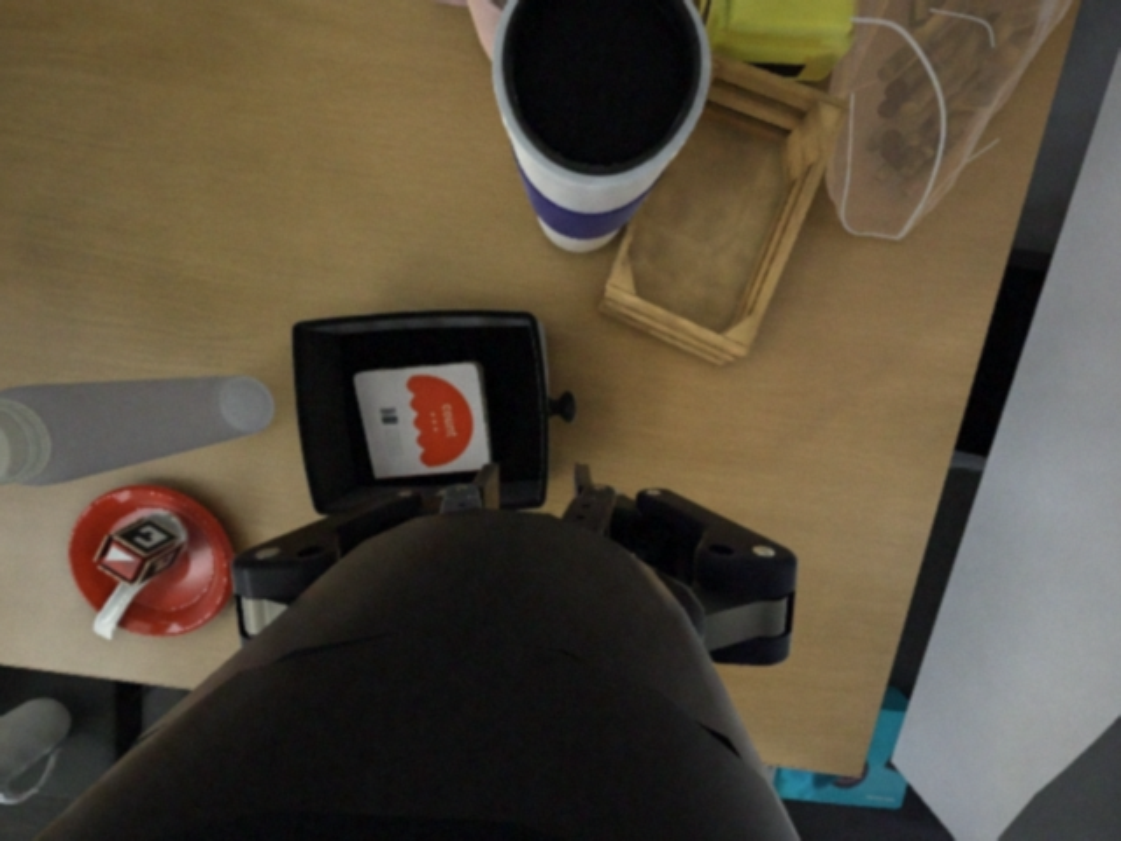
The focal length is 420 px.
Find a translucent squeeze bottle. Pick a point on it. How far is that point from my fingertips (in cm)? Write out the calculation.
Where the fingertips would meet: at (536, 486), depth ≈ 19.9 cm
Translucent squeeze bottle: at (191, 407), depth ≈ 26.8 cm
Forward = object depth − fingertip depth = 26.8 − 19.9 = 6.9 cm
Right of the fingertips ≈ -22.5 cm
Down from the fingertips ≈ -3.9 cm
Straight-line distance = √(forward² + right² + down²) = √(6.9² + (-22.5)² + (-3.9)²) = 23.9 cm
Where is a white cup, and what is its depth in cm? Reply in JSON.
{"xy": [580, 226], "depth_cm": 24.4}
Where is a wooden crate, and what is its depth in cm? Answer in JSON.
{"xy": [719, 242], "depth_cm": 33.0}
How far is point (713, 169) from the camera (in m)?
0.323
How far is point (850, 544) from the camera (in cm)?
36.9
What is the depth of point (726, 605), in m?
0.097
